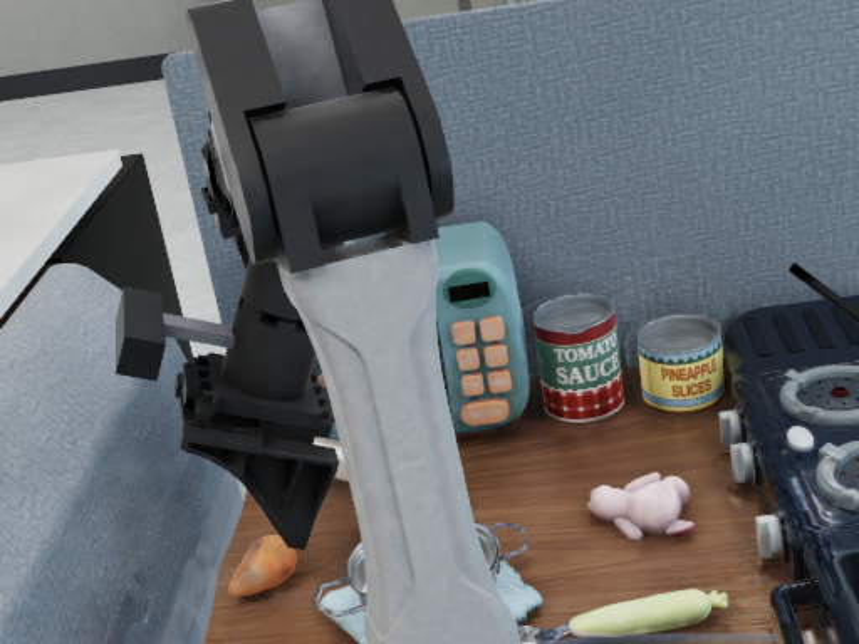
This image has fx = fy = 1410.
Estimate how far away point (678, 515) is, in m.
0.953
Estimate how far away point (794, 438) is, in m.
0.964
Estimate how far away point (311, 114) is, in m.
0.601
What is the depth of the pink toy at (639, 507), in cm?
99.9
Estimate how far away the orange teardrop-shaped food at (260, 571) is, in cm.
97.4
